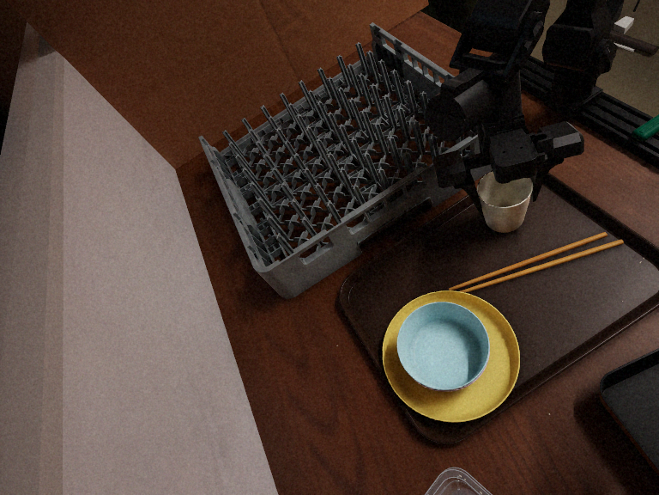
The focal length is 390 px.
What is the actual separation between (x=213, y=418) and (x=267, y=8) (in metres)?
0.861

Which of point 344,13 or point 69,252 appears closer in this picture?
point 69,252

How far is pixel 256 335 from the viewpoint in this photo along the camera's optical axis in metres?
0.705

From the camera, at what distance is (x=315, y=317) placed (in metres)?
0.682

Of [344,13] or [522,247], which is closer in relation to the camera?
[522,247]

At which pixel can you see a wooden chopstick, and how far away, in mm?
[607, 247], 560 mm

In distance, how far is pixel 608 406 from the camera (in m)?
0.440

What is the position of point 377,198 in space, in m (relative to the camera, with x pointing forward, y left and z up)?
(0.638, -0.078, 0.079)

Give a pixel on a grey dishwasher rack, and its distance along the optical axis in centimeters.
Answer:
(326, 262), 68.9 centimeters

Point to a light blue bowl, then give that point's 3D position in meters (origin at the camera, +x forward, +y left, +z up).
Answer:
(447,357), at (0.551, -0.166, -0.154)

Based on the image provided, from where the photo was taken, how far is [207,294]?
0.755 meters

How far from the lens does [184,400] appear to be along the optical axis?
48.2cm

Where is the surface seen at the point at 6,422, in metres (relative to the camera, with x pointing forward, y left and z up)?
(0.314, 0.259, -0.140)

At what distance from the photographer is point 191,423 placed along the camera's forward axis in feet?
1.541

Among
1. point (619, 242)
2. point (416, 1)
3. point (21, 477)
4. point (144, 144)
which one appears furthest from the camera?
point (416, 1)

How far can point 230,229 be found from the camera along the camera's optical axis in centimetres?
87.4

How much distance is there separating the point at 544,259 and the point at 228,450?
0.523 meters

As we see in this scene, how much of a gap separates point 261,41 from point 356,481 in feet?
3.058

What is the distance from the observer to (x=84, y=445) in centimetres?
32.0

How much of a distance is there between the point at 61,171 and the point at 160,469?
0.409 meters
